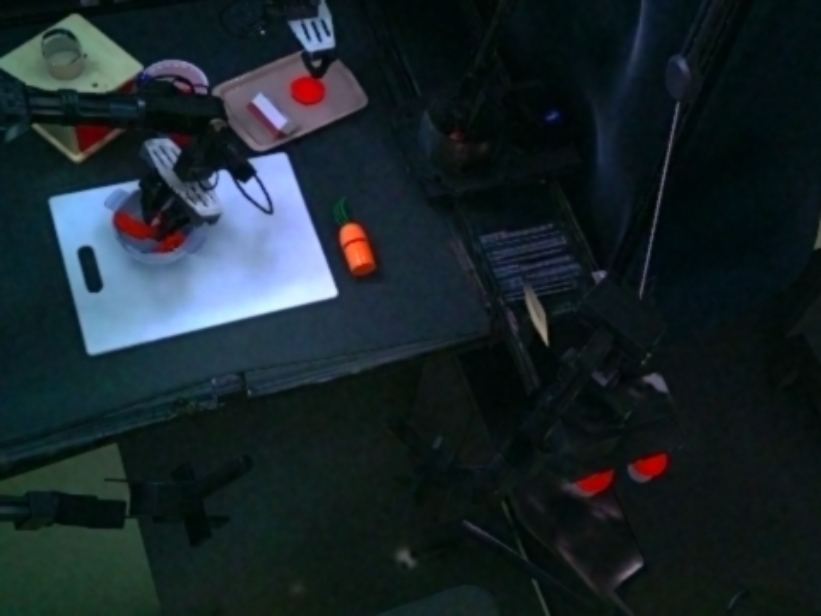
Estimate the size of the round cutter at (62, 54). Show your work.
Actual size ≈ 5.8 cm
Opposite edges: (42, 57), (83, 51)
Size in pixels = √((83 - 42)² + (57 - 51)²) = 41 px
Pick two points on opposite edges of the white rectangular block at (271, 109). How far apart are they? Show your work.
Actual size ≈ 7.7 cm
Opposite edges: (257, 95), (291, 131)
Size in pixels = √((291 - 257)² + (131 - 95)²) = 50 px
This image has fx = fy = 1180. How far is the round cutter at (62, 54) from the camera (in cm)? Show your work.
Distance from the camera = focal length · actual size / size in pixels = 1180 · 5.8 / 41 = 166.9 cm
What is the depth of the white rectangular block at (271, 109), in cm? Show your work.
Distance from the camera = focal length · actual size / size in pixels = 1180 · 7.7 / 50 = 181.7 cm
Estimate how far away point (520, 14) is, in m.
2.011
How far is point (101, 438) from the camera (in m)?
1.605
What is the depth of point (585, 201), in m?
2.025
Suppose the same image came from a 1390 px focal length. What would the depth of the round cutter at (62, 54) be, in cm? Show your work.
Distance from the camera = focal length · actual size / size in pixels = 1390 · 5.8 / 41 = 196.6 cm
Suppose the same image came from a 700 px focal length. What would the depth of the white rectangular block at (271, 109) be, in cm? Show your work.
Distance from the camera = focal length · actual size / size in pixels = 700 · 7.7 / 50 = 107.8 cm
